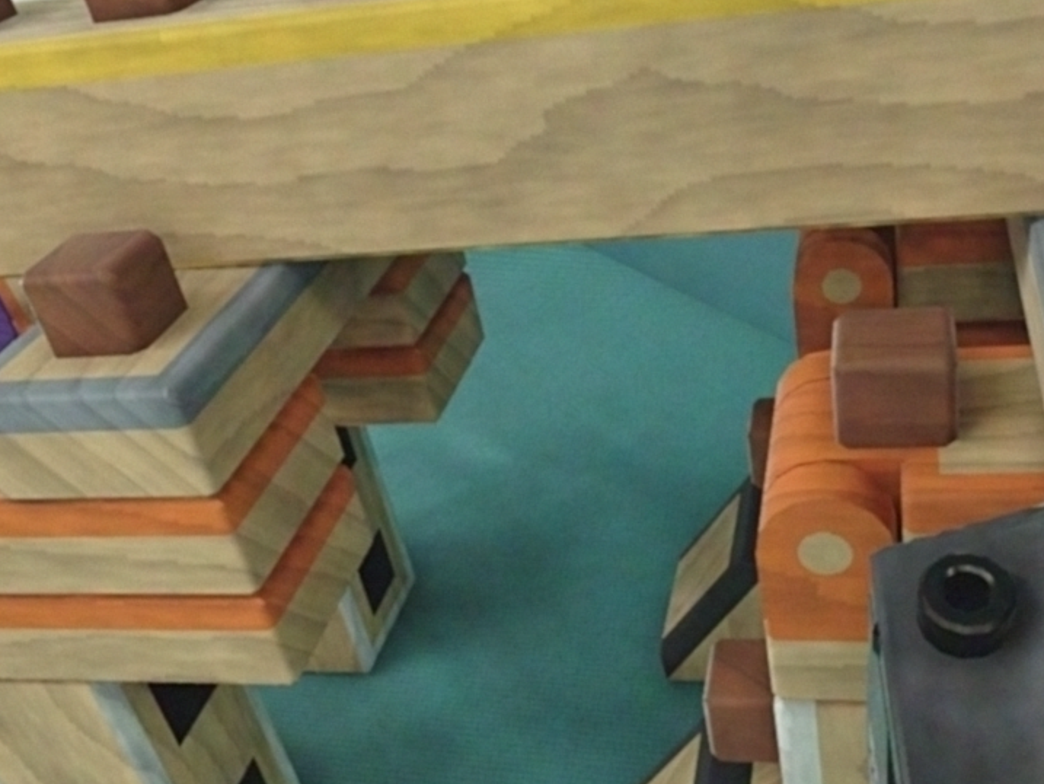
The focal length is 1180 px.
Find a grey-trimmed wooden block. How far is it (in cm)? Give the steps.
Position in the image: (111, 383)
Edges: (171, 262), (171, 498)
Apparent span = 498 - 262 = 236 px
Physical span ≈ 3.0 cm
Distance = focal length * physical span / apparent span = 1180 * 3.0 / 236 = 15.0 cm
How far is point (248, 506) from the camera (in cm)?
14.9
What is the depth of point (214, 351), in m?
0.143
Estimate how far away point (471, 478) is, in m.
0.311
